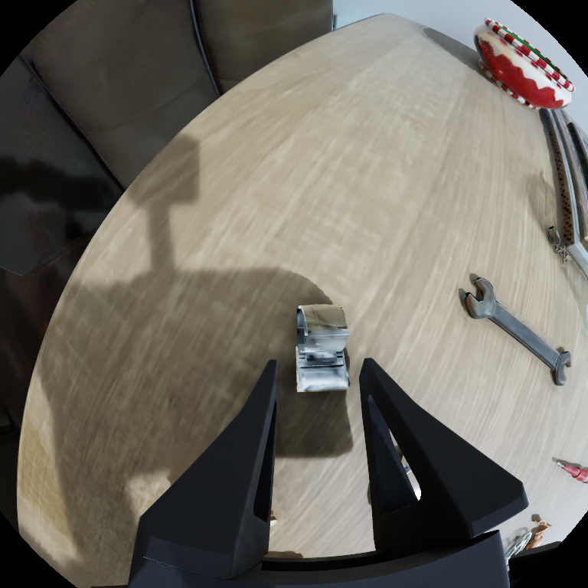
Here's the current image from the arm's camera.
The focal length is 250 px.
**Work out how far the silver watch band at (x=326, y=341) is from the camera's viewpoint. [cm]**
Roughly 8.5 cm.

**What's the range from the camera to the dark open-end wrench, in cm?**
Roughly 11.0 cm.

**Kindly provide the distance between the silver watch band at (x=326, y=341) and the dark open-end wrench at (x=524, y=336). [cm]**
Roughly 13.8 cm.

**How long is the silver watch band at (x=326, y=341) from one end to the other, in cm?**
Roughly 3.5 cm.

